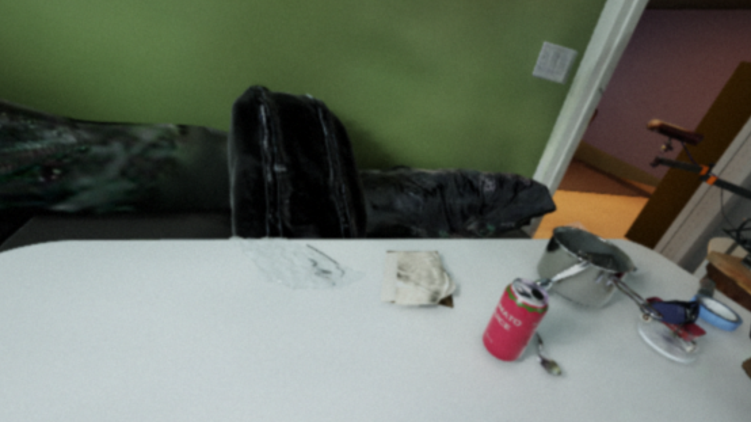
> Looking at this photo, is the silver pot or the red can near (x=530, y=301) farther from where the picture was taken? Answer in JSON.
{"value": "silver pot"}
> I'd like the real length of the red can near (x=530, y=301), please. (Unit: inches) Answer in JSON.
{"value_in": 5.1}
